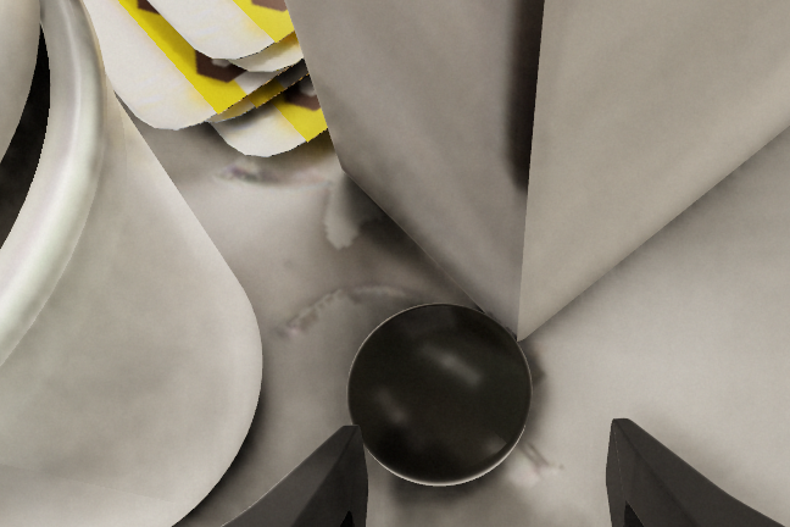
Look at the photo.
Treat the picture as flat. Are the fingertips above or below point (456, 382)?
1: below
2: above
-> 1: below
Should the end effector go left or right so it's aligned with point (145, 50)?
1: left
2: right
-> 1: left
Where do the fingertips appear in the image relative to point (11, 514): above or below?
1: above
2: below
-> 1: above
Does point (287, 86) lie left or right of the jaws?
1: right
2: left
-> 2: left
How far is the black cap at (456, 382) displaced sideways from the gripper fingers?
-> Left by 0.5 cm
